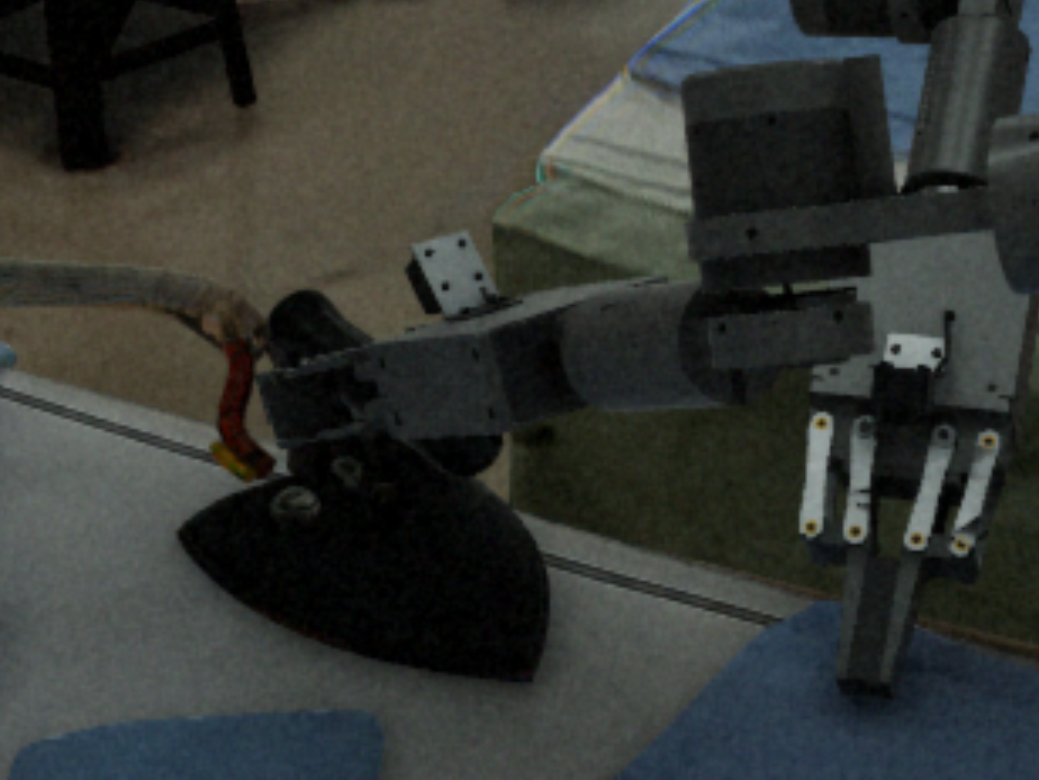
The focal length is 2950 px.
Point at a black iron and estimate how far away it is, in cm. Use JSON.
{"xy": [477, 582], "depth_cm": 129.6}
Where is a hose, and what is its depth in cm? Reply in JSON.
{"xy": [210, 308], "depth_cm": 139.3}
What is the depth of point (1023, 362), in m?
1.288
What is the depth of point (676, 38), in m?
2.479
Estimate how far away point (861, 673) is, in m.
1.229
